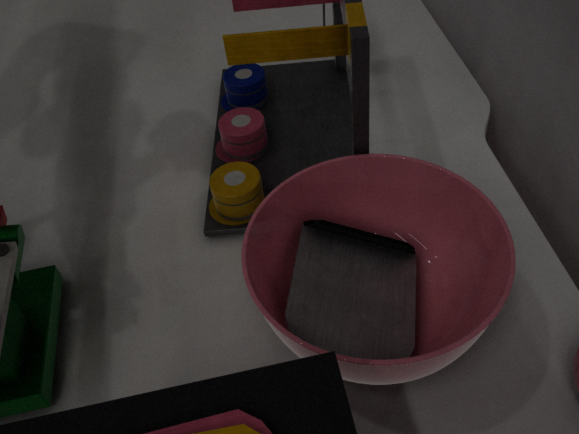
please estimate depth for the yellow tin at [240, 187]
I need it in cm.

41.9 cm

please estimate depth for the pink tin at [244, 129]
I need it in cm.

46.4 cm

please estimate depth for point [331, 126]
I need it in cm.

50.0 cm

please estimate depth for point [354, 391]
I need it in cm.

34.3 cm

